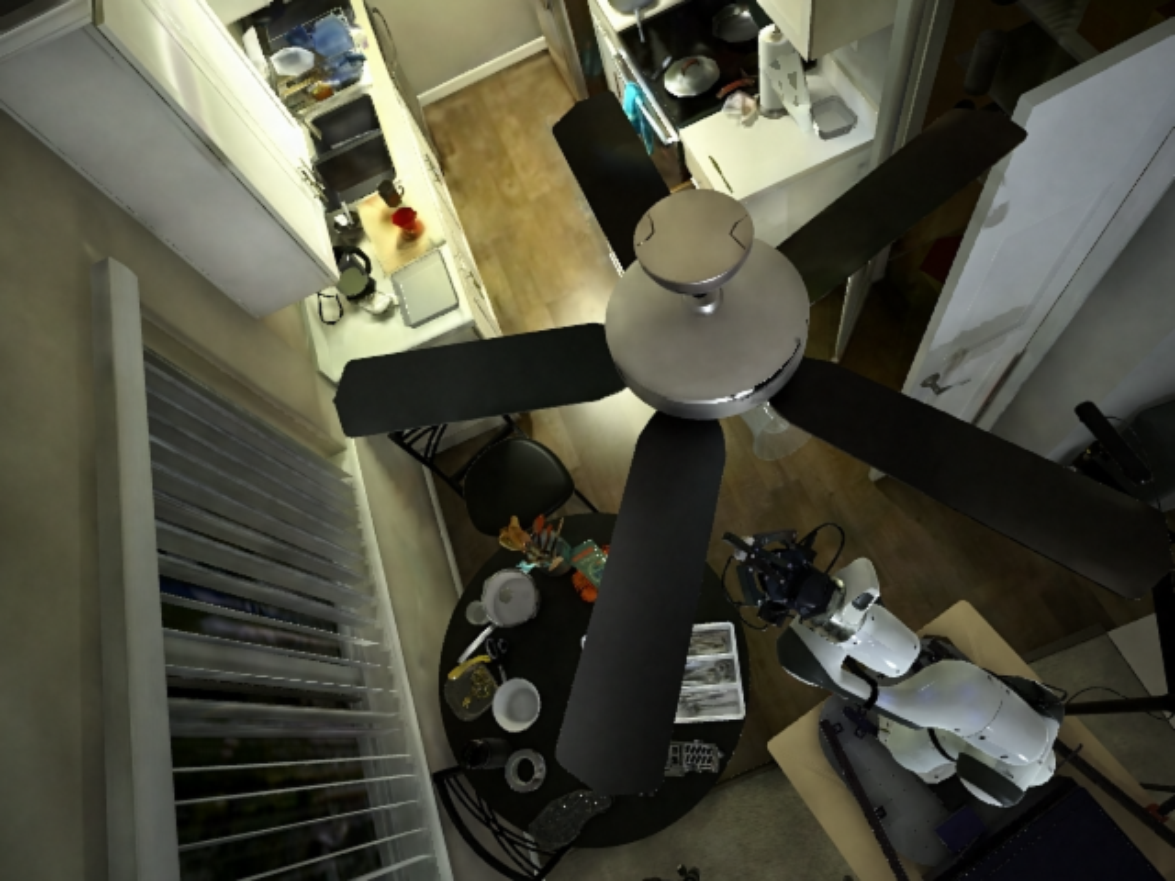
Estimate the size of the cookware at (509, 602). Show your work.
Physical span ≈ 19.6 cm
Edges: (509, 568), (509, 627)
Span in the image = 627 - 568 = 59 px
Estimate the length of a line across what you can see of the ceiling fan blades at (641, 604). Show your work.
Physical span ≈ 13.8 cm
Edges: (596, 595), (695, 615)
Span in the image = sqrt((695 - 596)^2 + (615 - 595)^2) = 101 px
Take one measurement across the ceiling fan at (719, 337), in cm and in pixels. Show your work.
Physical span ≈ 28.5 cm
Edges: (683, 418), (764, 242)
Span in the image = sqrt((764 - 683)^2 + (418 - 242)^2) = 194 px
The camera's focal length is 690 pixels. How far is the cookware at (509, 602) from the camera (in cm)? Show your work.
Depth = focal length * physical span / span in the image = 690 * 19.6 / 59 = 229.2 cm
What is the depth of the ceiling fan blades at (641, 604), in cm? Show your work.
Depth = focal length * physical span / span in the image = 690 * 13.8 / 101 = 94.3 cm
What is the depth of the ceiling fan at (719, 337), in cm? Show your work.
Depth = focal length * physical span / span in the image = 690 * 28.5 / 194 = 101.4 cm
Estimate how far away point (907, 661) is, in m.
1.015
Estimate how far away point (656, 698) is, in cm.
91.9
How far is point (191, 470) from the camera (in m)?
1.825
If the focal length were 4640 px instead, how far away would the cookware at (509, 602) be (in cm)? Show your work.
Depth = focal length * physical span / span in the image = 4640 * 19.6 / 59 = 1541.4 cm
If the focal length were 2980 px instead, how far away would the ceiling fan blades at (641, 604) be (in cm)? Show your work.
Depth = focal length * physical span / span in the image = 2980 * 13.8 / 101 = 407.2 cm
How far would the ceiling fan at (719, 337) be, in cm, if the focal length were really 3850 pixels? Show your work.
Depth = focal length * physical span / span in the image = 3850 * 28.5 / 194 = 565.6 cm
